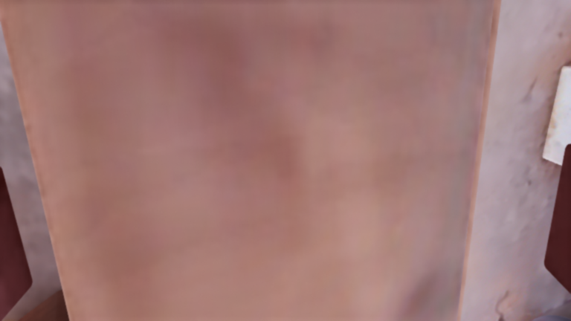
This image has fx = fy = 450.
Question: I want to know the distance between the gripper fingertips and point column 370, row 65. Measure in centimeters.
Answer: 2.9 centimeters

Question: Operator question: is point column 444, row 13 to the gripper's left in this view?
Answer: No

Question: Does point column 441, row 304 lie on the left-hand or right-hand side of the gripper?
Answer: Right

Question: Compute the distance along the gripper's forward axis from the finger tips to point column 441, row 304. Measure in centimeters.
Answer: 1.3 centimeters

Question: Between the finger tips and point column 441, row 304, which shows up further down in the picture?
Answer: Point column 441, row 304

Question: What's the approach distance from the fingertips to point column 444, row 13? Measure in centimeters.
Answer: 1.1 centimeters

